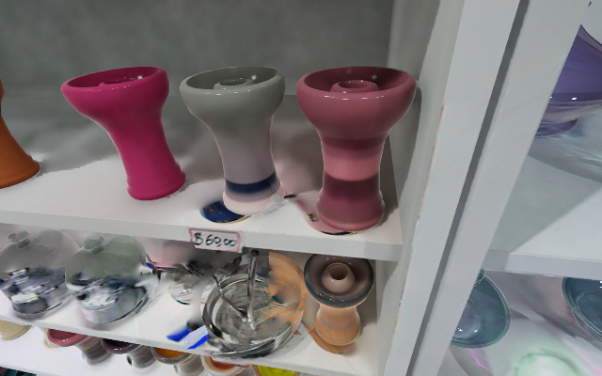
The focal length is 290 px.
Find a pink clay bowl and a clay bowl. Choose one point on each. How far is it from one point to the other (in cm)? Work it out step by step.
Pink clay bowl: at (330, 101), depth: about 12.6 cm
Clay bowl: at (234, 91), depth: about 14.1 cm
Difference in the image plane: about 4.5 cm
Depth difference = 14.1 - 12.6 = 1.5 cm
Distance = sqrt(difference in the image plane^2 + depth difference^2) = sqrt(4.5^2 + 1.5^2) = 4.7 cm
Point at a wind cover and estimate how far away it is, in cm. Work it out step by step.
Location: (126, 279)
Edges: (86, 239), (134, 312)
Size in the image = sqrt((134 - 86)^2 + (312 - 239)^2) = 87 px
Actual size: about 8.9 cm
Depth = focal length * actual size / size in the image = 290 * 8.9 / 87 = 29.7 cm
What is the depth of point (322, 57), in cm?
37.9
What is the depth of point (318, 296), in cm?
22.5
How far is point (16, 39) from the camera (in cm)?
44.6
